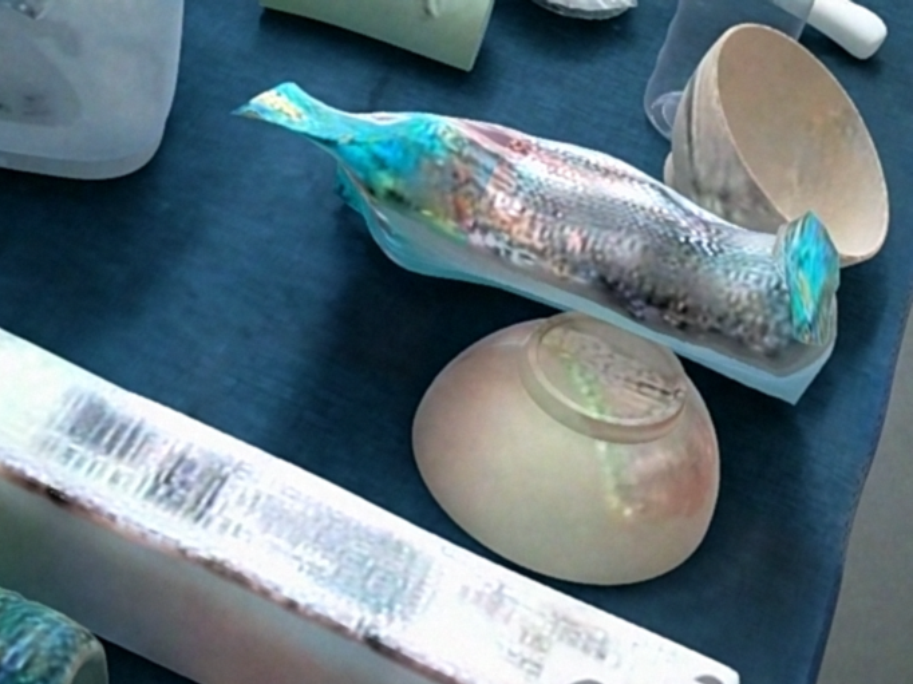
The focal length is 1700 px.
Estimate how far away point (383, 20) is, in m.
0.79
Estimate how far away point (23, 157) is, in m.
0.70
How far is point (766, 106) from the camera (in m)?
0.77
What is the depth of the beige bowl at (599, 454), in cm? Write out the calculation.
True size ≈ 11.4 cm
Edge pixels: (428, 388), (714, 504)
Size in pixels = sqrt((714 - 428)^2 + (504 - 388)^2) = 309 px
Distance = focal length * true size / size in pixels = 1700 * 11.4 / 309 = 62.7 cm
